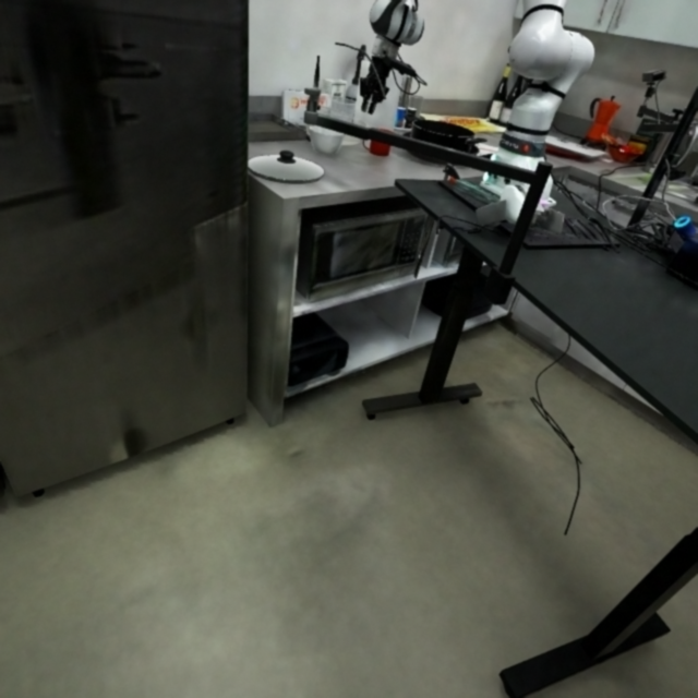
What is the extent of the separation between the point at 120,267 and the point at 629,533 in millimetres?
1866

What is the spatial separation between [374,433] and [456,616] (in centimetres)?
72.2

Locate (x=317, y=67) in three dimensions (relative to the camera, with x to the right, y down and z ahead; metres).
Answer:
(-0.074, -0.667, 1.133)

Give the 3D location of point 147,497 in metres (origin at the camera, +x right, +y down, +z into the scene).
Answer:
(-0.654, 0.484, 1.557)

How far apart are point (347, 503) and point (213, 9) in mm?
1431

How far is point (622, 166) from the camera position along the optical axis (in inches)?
89.27

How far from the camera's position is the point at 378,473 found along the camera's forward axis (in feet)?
5.792

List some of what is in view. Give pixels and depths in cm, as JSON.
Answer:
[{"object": "lid", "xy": [264, 164], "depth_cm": 146.5}]

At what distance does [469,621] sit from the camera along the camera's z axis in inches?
54.52

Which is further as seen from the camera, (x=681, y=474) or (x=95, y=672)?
(x=681, y=474)

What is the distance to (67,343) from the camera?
123.4 centimetres

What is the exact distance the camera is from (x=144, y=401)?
4.863 ft

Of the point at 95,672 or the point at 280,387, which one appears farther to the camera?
the point at 280,387

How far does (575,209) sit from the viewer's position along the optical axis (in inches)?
58.45

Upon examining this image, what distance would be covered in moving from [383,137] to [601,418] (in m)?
1.797

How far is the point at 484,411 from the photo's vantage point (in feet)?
6.964

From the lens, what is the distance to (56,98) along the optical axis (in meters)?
0.947

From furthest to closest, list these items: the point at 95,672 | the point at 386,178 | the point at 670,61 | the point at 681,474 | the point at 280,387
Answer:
the point at 670,61, the point at 681,474, the point at 280,387, the point at 386,178, the point at 95,672
